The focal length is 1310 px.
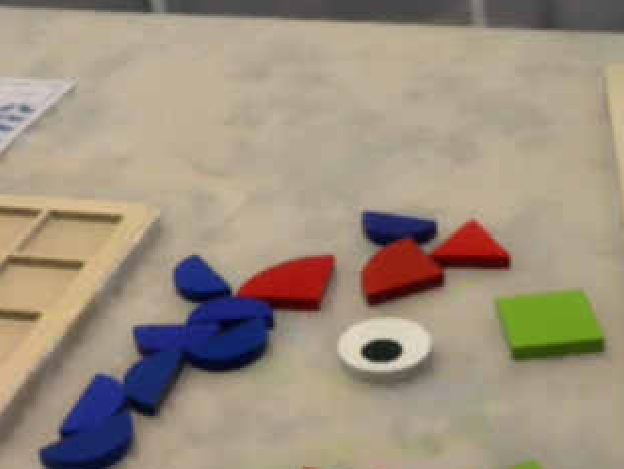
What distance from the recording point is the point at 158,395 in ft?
1.115

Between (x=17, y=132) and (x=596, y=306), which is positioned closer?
(x=596, y=306)

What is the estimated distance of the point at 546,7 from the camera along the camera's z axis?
564 mm

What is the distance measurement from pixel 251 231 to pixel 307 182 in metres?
0.036

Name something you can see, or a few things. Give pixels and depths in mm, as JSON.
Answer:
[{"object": "red quarter circle", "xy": [390, 279], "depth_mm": 379}, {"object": "blue half disc", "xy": [221, 308], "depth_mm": 373}]

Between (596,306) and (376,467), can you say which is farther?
(596,306)

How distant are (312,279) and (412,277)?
0.030 metres

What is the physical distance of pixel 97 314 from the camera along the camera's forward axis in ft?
1.267

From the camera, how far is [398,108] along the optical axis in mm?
496

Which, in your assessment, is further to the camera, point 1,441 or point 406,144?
point 406,144

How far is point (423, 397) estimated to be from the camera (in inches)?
13.31

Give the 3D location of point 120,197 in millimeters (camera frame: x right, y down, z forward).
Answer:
(-66, -13, 450)

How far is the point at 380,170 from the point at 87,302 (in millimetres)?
121

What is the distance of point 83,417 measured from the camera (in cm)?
33.4

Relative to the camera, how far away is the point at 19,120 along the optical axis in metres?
0.508

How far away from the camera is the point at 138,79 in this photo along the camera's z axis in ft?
1.774

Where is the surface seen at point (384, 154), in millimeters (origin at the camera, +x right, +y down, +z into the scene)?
(26, -28, 462)

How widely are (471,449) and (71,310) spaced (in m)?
0.126
